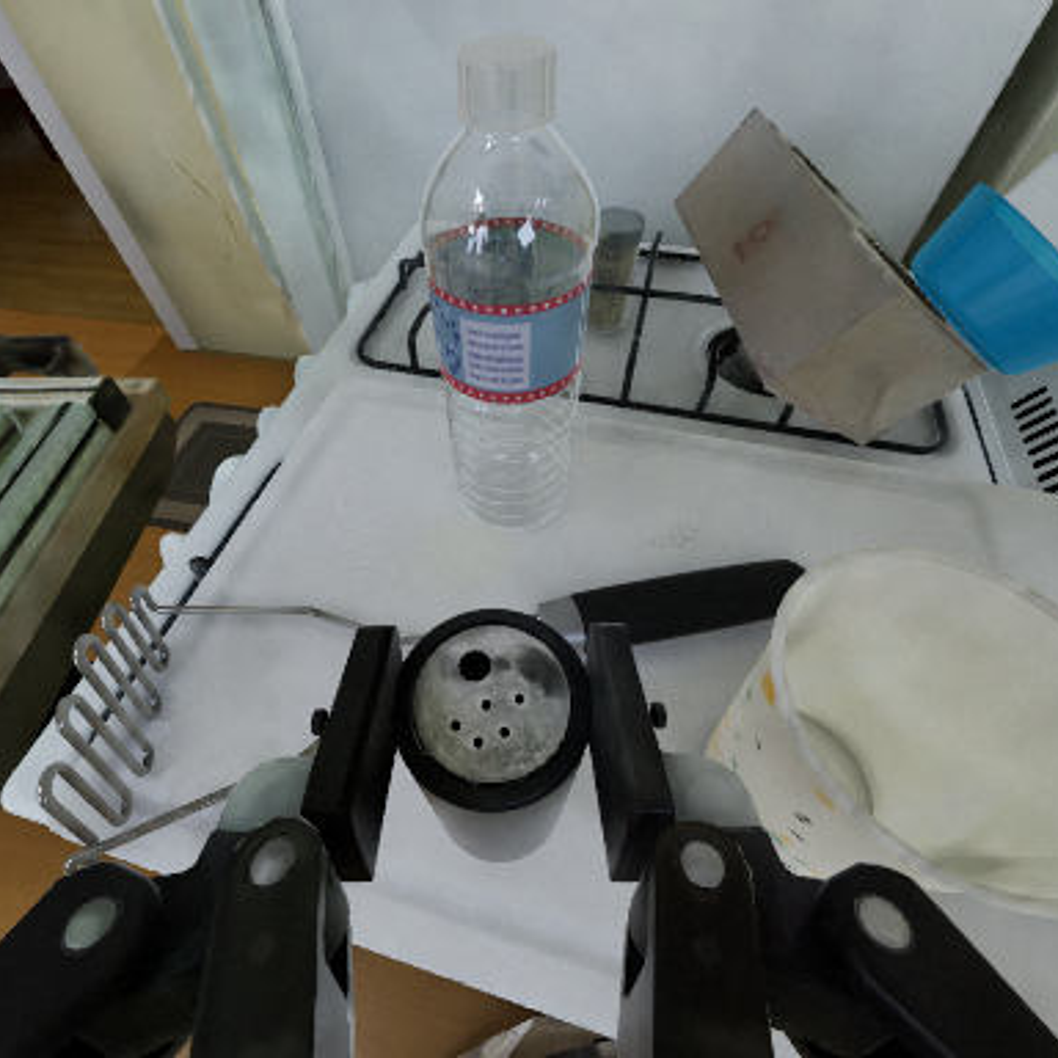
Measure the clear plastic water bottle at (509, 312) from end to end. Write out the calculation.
Physical span ≈ 16.9 cm
Edge pixels: (509, 132), (509, 531)
Apparent span = 531 - 132 = 399 px
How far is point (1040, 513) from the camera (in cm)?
29.4
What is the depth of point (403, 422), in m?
0.348
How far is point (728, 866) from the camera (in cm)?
6.5
